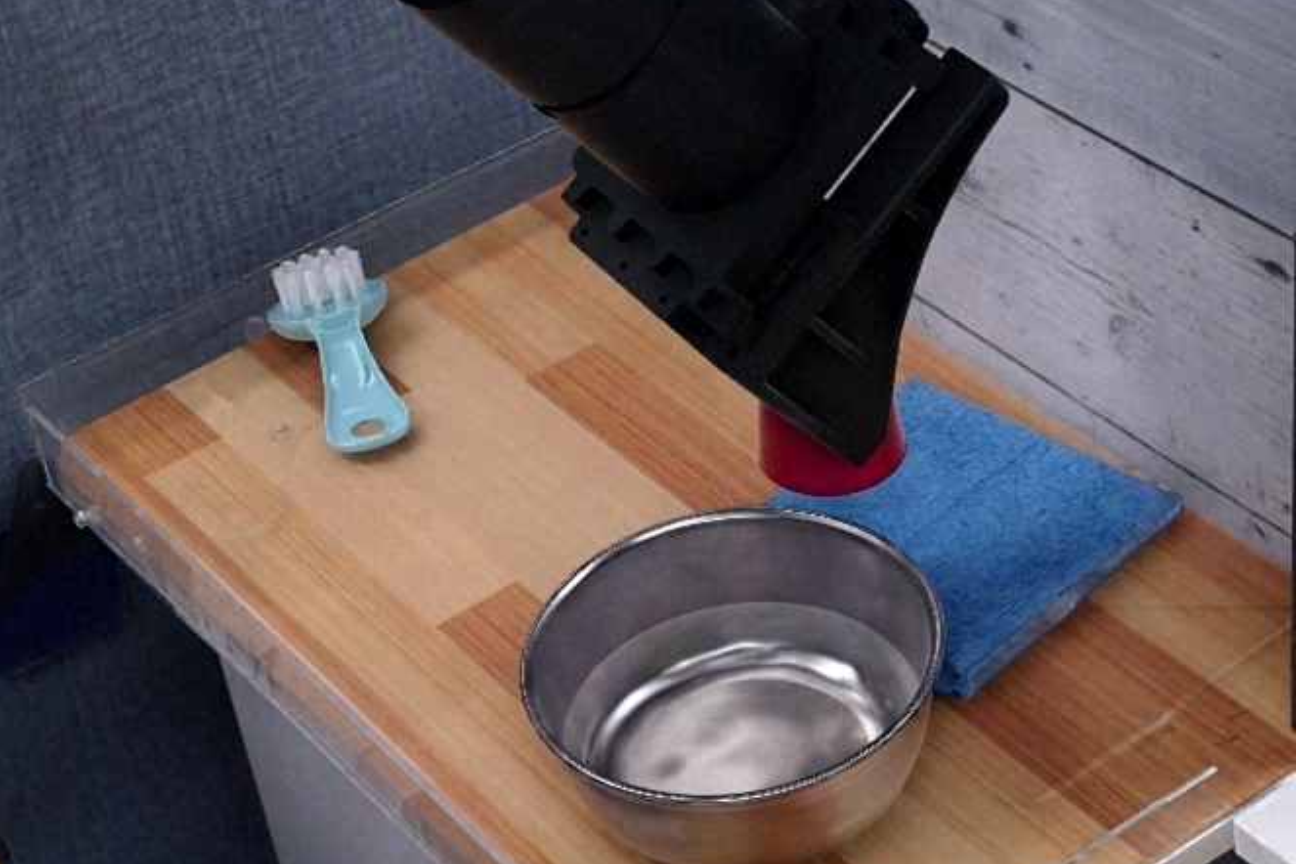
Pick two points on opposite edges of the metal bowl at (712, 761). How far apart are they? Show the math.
True size ~ 11.1 cm
Opposite edges: (520, 690), (931, 690)
Apparent size = 931 - 520 = 411 px
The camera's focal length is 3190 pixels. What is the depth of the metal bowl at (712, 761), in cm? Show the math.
Depth = focal length * true size / apparent size = 3190 * 11.1 / 411 = 86.2 cm
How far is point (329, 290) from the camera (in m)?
1.091
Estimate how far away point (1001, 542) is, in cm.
93.8
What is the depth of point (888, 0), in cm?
80.5
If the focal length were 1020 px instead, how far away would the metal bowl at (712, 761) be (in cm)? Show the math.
Depth = focal length * true size / apparent size = 1020 * 11.1 / 411 = 27.5 cm
